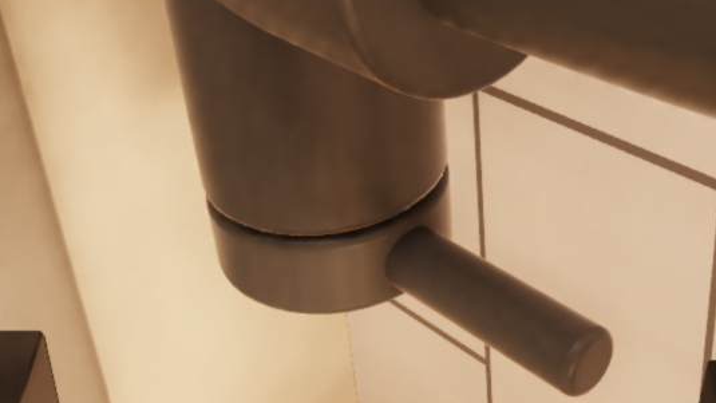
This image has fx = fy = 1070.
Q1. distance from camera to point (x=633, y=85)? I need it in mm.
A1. 73 millimeters.

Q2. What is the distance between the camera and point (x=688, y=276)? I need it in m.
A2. 0.13 meters.

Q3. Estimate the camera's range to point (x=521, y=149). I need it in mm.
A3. 139 millimeters.

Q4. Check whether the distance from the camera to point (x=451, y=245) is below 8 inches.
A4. Yes.

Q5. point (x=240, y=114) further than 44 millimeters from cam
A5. Yes.

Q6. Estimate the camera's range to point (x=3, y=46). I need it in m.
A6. 0.13 meters.

